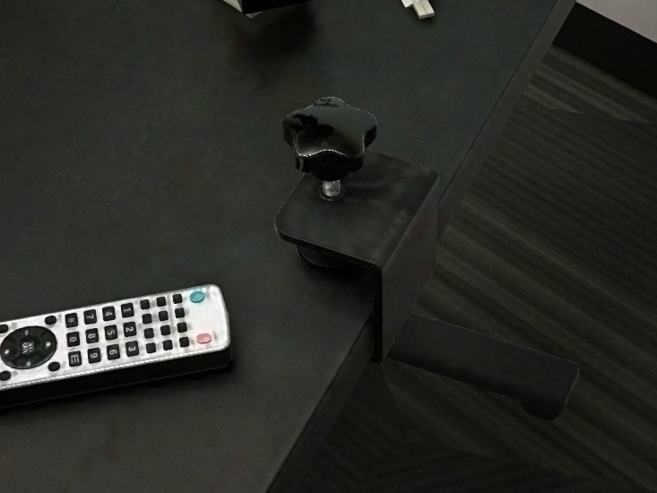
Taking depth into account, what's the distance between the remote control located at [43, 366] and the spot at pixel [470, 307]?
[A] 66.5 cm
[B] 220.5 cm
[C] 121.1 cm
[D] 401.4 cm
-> [C]
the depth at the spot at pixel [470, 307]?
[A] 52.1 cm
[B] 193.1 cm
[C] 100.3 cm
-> [B]
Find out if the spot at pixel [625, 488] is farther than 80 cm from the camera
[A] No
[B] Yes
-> [B]
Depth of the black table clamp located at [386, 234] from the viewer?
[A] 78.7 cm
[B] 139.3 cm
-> [A]
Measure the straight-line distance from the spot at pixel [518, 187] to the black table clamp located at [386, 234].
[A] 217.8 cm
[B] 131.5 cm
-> [B]
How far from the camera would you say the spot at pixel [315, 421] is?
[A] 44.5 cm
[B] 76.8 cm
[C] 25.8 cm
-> [B]
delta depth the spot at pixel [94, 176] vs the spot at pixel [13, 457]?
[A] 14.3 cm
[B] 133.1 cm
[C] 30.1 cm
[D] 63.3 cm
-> [A]
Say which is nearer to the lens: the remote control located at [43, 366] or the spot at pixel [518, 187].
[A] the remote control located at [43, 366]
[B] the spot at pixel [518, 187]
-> [A]
